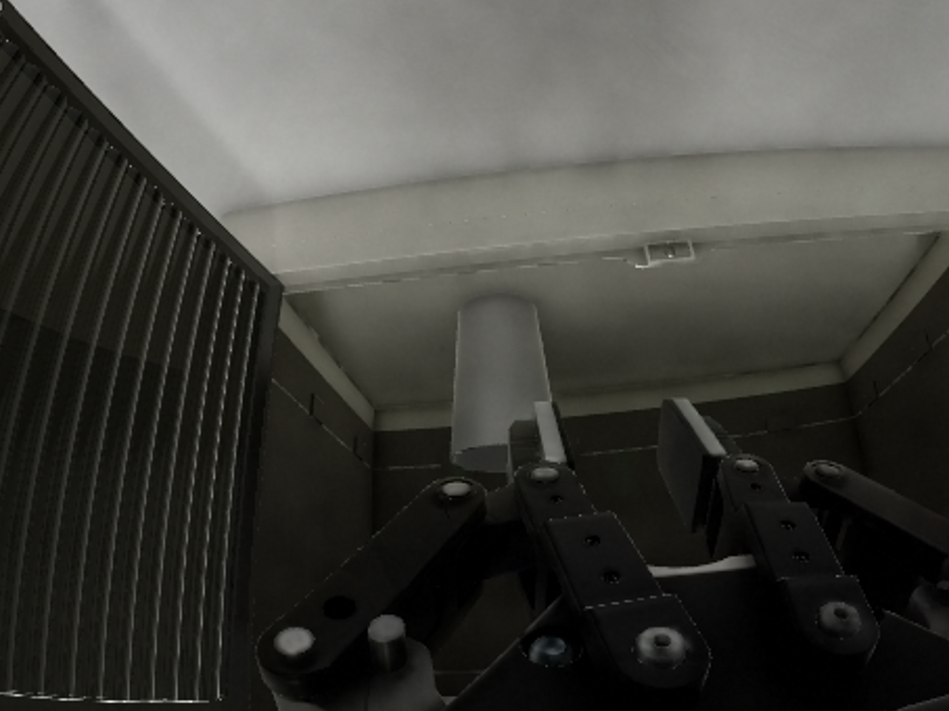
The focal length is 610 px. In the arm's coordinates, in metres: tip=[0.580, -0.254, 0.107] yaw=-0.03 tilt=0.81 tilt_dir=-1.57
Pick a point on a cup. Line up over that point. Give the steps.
Cup: pixel (488, 385)
Where the gripper would land: (549, 71)
Gap right in the image ≈ -0.025 m
Gap up in the image ≈ -0.164 m
Image right, in the arm's axes = (cos(yaw), sin(yaw)) = (cos(-0.03), sin(-0.03)) = (1.000, -0.030)
Image up, in the arm's axes = (-sin(yaw), cos(yaw)) = (0.030, 1.000)
Move = gap right * image right + gap up * image up = -0.025 * (1.000, -0.030) + (-0.164) * (0.030, 1.000) = (-0.030, -0.163) m
Target = tip + move = (0.580, -0.254) + (-0.030, -0.163) = (0.550, -0.417) m
Length of the move = sqrt((-0.030)^2 + (-0.163)^2) = 0.166 m
Lined up before the move (within 0.02 m)? 0.166 >= 0.02, so no
